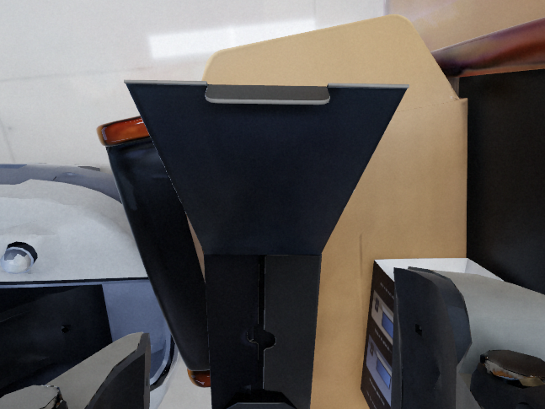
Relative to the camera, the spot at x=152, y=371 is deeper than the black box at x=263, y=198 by 0.53 m.
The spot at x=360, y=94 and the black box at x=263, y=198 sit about 0.08 m from each other.
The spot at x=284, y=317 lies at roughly 0.29 m from the camera.
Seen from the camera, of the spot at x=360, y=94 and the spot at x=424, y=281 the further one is the spot at x=360, y=94.
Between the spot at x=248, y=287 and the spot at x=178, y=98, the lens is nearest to the spot at x=178, y=98.
